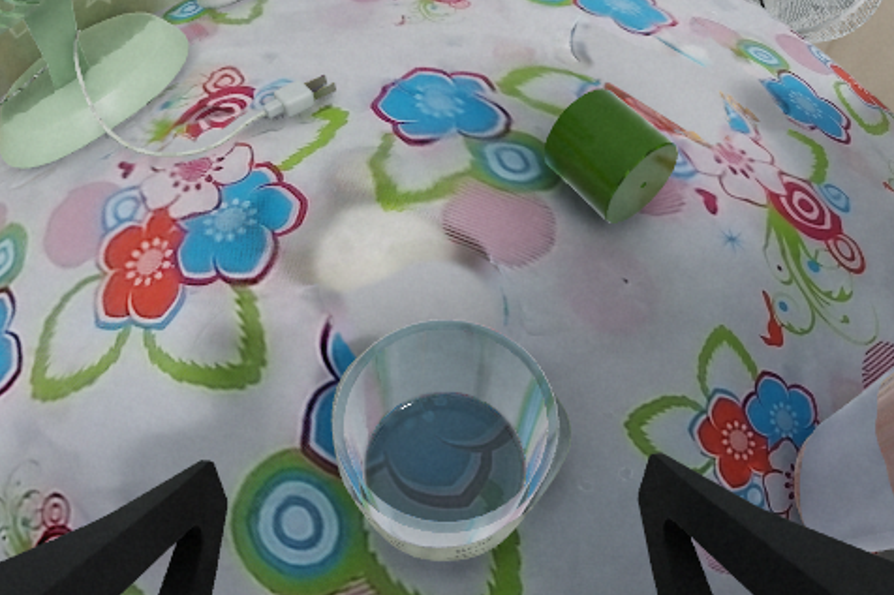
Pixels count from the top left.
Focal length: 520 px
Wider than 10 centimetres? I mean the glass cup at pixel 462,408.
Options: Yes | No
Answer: No
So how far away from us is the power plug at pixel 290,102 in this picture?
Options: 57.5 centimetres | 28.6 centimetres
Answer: 28.6 centimetres
